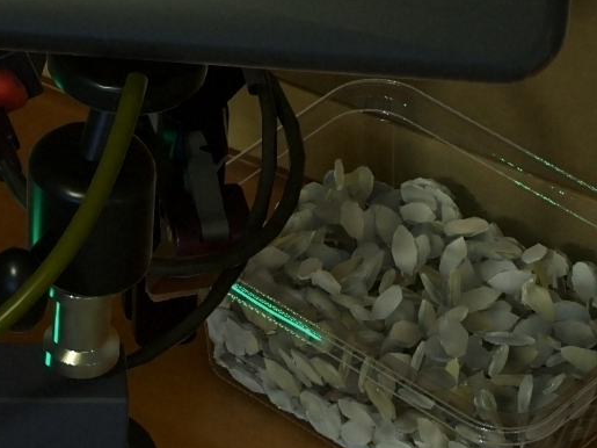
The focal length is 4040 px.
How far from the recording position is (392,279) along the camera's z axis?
1506 millimetres

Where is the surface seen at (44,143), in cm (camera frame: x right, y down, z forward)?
(-5.1, -1.6, 81.4)

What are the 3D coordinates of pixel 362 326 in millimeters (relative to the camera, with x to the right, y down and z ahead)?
(24, 38, 1502)

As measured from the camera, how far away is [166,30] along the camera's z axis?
0.787 m

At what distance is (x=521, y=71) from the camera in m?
0.784

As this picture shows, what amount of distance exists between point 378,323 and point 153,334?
113 millimetres

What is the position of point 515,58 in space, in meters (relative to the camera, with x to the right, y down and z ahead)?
(0.042, -0.032, 0.783)

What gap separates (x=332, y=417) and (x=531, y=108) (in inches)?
5.85

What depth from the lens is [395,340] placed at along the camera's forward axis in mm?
1477

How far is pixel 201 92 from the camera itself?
1308mm

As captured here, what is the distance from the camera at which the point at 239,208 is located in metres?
1.321

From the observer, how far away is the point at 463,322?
1.499m

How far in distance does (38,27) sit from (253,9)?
42 millimetres

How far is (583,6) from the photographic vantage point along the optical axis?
1497 mm

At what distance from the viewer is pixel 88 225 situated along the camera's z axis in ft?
2.508
